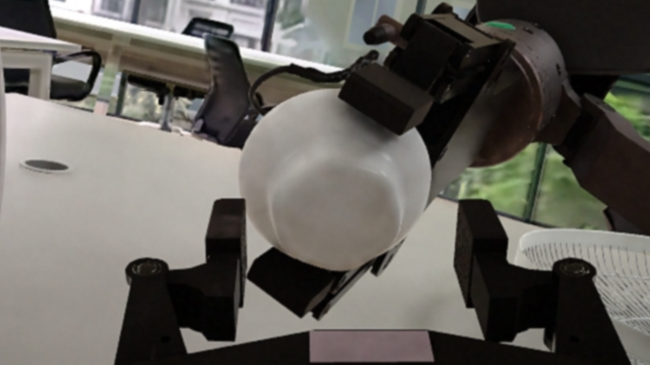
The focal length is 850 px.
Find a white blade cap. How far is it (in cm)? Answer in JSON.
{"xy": [299, 194], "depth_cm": 20.3}
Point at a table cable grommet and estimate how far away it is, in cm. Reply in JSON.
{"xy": [37, 163], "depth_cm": 104.7}
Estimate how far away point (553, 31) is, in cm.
39.7
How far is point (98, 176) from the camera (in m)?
1.034
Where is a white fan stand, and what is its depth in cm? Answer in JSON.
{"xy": [0, 89], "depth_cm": 35.3}
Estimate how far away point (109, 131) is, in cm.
135.5
